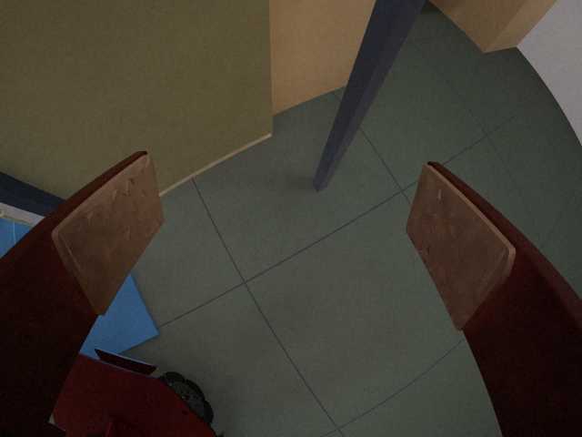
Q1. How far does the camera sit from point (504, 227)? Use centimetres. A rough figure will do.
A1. 4 centimetres

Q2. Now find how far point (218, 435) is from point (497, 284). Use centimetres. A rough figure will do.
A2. 75 centimetres

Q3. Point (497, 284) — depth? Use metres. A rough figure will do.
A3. 0.03 metres

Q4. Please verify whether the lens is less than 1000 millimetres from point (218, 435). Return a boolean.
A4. true

